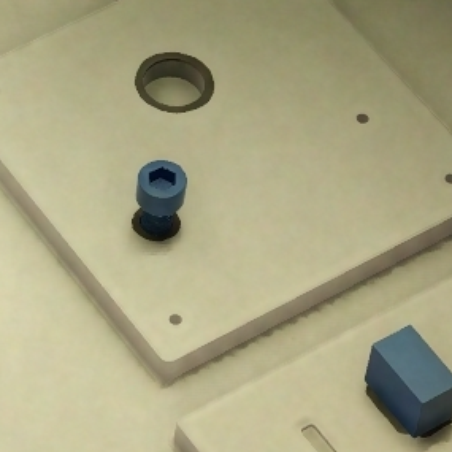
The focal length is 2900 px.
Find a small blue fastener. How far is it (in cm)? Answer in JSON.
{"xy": [156, 181], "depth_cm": 76.1}
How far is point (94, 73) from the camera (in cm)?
80.0
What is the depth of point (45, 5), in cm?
82.5
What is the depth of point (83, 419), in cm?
74.5
